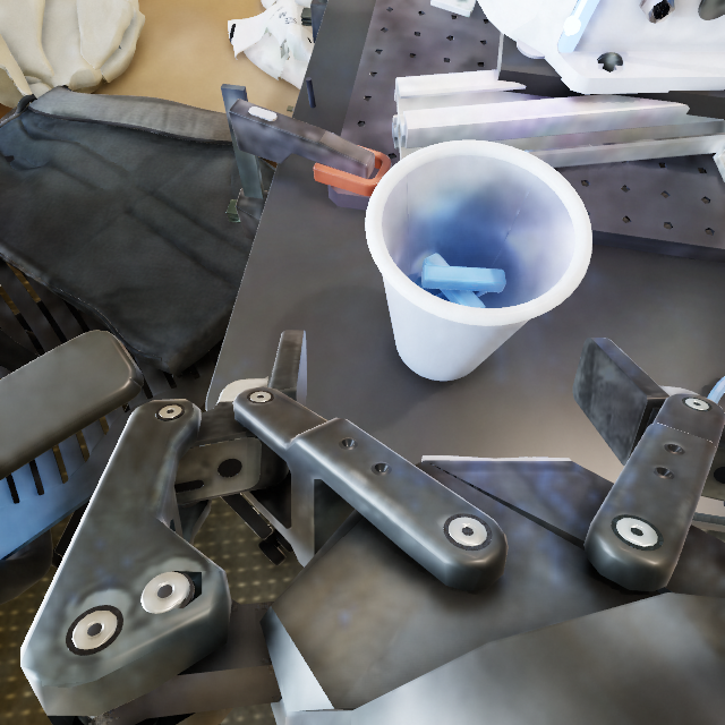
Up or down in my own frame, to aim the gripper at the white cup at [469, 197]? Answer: Up.
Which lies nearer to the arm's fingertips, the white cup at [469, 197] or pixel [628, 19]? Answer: The white cup at [469, 197].
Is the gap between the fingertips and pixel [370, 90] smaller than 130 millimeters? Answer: No.
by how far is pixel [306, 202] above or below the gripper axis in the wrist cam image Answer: Up by 10 millimeters.
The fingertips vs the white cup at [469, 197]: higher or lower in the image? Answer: Lower.
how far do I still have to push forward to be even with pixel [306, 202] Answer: Approximately 198 millimeters.
